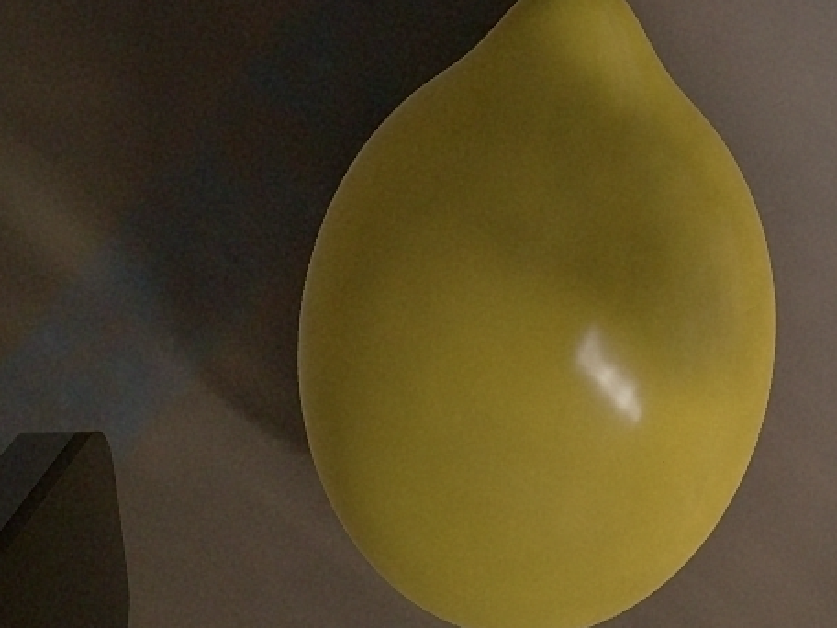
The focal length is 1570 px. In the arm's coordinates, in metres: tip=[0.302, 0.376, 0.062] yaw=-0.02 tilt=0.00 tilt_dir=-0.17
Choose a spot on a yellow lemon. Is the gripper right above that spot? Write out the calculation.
Yellow lemon: pixel (498, 340)
Spot straight below the gripper: (572, 389)
Offset right in the image: about -0.008 m
Offset up in the image: about 0.006 m
Image right, in the arm's axes = (cos(yaw), sin(yaw)) = (cos(-0.02), sin(-0.02)) = (1.000, -0.020)
Image up, in the arm's axes = (-sin(yaw), cos(yaw)) = (0.020, 1.000)
Move = offset right * image right + offset up * image up = -0.008 * (1.000, -0.020) + 0.006 * (0.020, 1.000) = (-0.008, 0.006) m
Target = tip + move = (0.302, 0.376) + (-0.008, 0.006) = (0.294, 0.382) m
Distance to move = sqrt((-0.008)^2 + 0.006^2) = 0.010 m
Lined up (within 0.02 m)? 0.010 < 0.02, so yes
